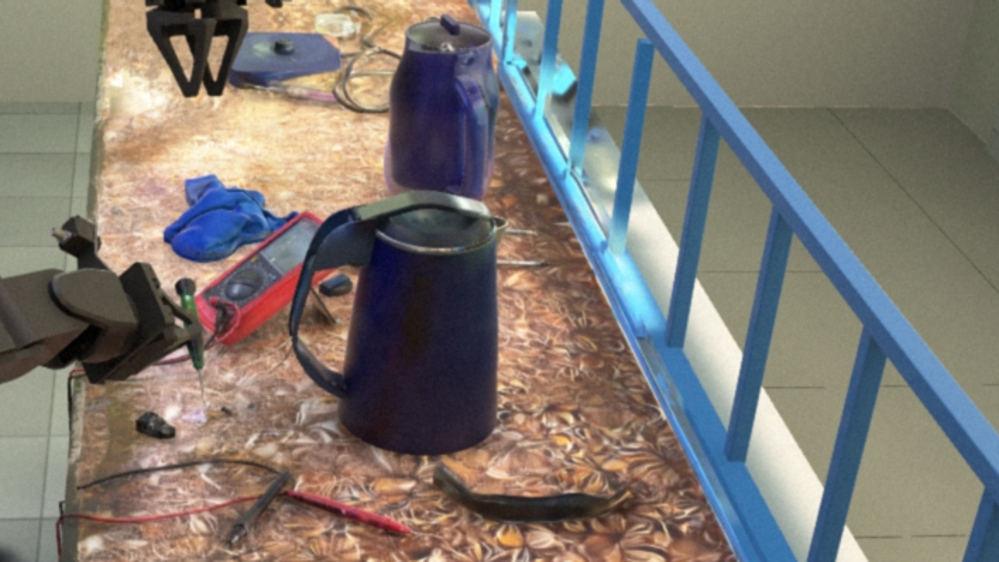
Tell me the width of the dark blue kettle seen at 392,373 in the real world. Answer: I'd estimate 0.20 m.
Work out which of the blue kettle seen at 445,75 and the red test probe seen at 357,514 is closer to the camera. Answer: The red test probe is closest.
Of the blue cloth rag seen at 203,233 and the dark blue kettle seen at 392,373, which sits deeper in the scene? Answer: Probably the blue cloth rag.
